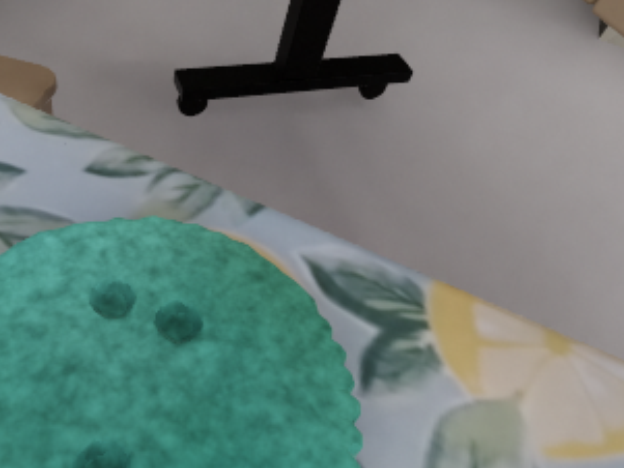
the green round sponge seen at (x=233, y=392) → the spot at (x=106, y=183) length (mm): 105
the green round sponge seen at (x=233, y=392) distance from viewpoint (mm): 127
the spot at (x=206, y=398) range from camera (mm): 125
